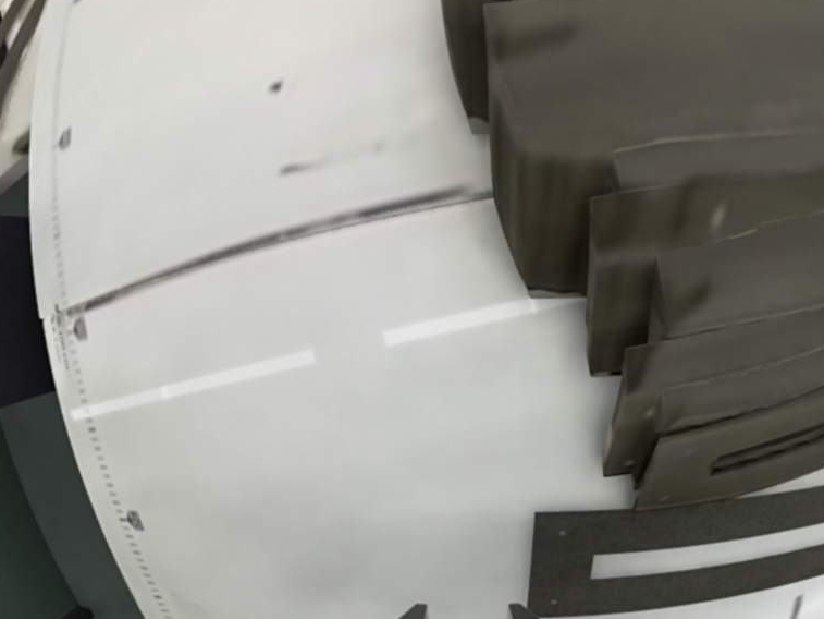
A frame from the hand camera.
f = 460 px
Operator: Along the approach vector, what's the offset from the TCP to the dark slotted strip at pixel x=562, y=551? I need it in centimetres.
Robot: Something like 3.3cm.
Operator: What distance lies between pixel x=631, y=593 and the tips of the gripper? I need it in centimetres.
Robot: Estimated at 8.1cm.
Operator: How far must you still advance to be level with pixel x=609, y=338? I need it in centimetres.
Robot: That'd be 2.0cm.
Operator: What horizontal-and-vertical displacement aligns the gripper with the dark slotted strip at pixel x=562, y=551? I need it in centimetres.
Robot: Correction is 3.8cm right and 0.1cm up.
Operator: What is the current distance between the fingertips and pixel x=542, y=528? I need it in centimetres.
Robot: Something like 4.6cm.
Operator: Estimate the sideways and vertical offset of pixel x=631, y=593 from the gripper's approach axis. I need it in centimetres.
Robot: The gripper should go 7.1cm right and 2.4cm down.
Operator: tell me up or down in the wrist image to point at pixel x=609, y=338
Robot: Nudge it up.
